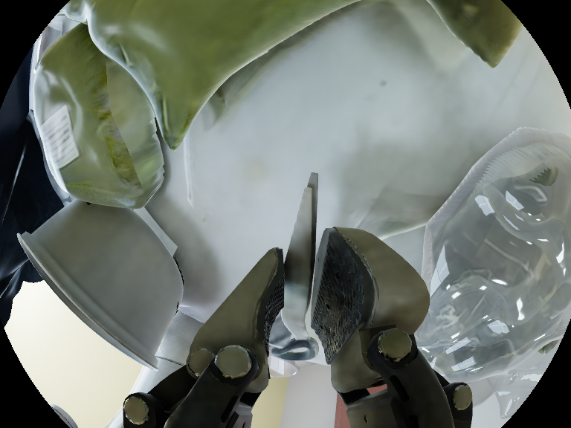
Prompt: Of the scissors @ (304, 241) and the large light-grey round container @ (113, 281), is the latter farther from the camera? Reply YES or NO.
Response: YES

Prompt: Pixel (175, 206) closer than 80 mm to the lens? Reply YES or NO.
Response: NO

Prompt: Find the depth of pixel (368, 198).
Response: 152 mm

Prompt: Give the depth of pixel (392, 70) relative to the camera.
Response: 100 mm

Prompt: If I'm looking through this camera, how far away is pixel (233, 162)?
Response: 155 mm

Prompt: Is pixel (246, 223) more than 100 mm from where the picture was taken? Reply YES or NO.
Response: YES

